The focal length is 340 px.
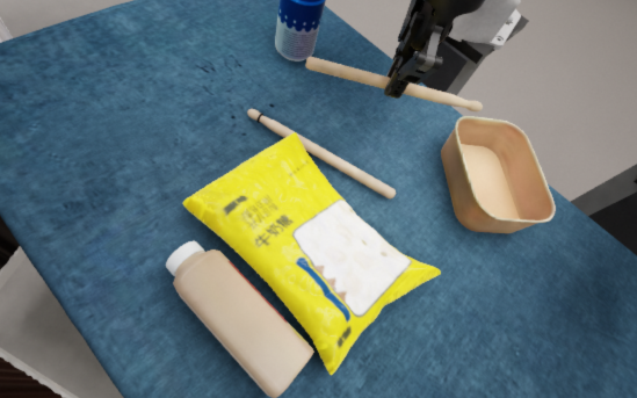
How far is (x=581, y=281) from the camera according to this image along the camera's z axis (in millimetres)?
479

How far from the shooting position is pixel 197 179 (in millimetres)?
427

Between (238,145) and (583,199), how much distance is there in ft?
2.474

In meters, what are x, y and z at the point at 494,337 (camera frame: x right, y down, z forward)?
(0.206, 0.162, 0.412)

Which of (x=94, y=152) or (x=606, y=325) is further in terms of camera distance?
(x=606, y=325)

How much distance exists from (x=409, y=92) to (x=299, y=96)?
16.9 cm

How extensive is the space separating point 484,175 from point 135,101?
513 mm

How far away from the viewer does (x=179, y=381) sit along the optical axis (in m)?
0.319

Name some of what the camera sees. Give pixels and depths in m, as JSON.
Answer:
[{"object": "wooden drumstick", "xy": [333, 67], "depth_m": 0.431}, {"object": "yellow snack bag", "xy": [304, 233], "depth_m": 0.367}, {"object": "beige open box", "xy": [512, 175], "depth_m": 0.527}, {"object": "beige drink bottle", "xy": [215, 292], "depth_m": 0.313}]

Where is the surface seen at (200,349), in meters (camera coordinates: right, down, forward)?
(-0.119, 0.151, 0.336)

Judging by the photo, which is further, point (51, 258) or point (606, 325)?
point (606, 325)

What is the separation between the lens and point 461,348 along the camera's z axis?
1.299 feet

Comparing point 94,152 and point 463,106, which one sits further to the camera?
point 463,106

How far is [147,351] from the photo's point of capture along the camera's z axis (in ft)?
1.065

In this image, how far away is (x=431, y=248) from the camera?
0.452 metres

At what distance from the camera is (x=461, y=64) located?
687 mm

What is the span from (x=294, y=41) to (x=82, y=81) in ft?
0.999

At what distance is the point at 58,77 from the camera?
17.97 inches
